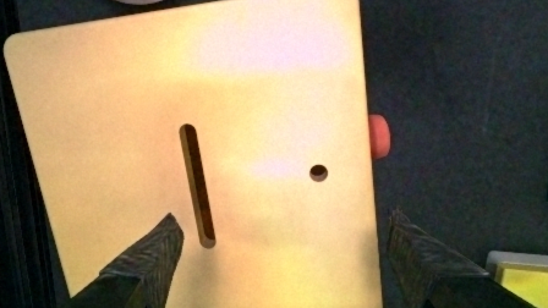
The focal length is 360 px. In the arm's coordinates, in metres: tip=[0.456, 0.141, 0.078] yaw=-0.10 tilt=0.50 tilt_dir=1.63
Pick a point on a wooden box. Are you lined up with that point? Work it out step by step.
Wooden box: pixel (284, 191)
Going straight down, the gripper lands at: (285, 180)
Gap right in the image ≈ 0.000 m
Gap up in the image ≈ -0.005 m
Image right, in the arm's axes = (cos(yaw), sin(yaw)) = (cos(-0.10), sin(-0.10)) = (0.995, -0.100)
Image up, in the arm's axes = (-sin(yaw), cos(yaw)) = (0.100, 0.995)
Move = gap right · image right + gap up · image up = 0.000 · (0.995, -0.100) + (-0.005) · (0.100, 0.995) = (-0.001, -0.005) m
Target = tip + move = (0.456, 0.141) + (-0.001, -0.005) = (0.455, 0.136) m
Length of the move = √((-0.001)² + (-0.005)²) = 0.005 m
Lined up (within 0.02 m)? 0.005 < 0.02, so yes
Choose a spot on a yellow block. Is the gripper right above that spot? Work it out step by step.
Yellow block: pixel (514, 258)
Going straight down, the gripper lands at: (285, 180)
Gap right in the image ≈ 0.160 m
Gap up in the image ≈ -0.085 m
Image right, in the arm's axes = (cos(yaw), sin(yaw)) = (cos(-0.10), sin(-0.10)) = (0.995, -0.100)
Image up, in the arm's axes = (-sin(yaw), cos(yaw)) = (0.100, 0.995)
Move = gap right · image right + gap up · image up = 0.160 · (0.995, -0.100) + (-0.085) · (0.100, 0.995) = (0.151, -0.101) m
Target = tip + move = (0.456, 0.141) + (0.151, -0.101) = (0.607, 0.040) m
Length of the move = √(0.151² + (-0.101)²) = 0.182 m
Lined up (within 0.02 m)? 0.182 ≥ 0.02, so no
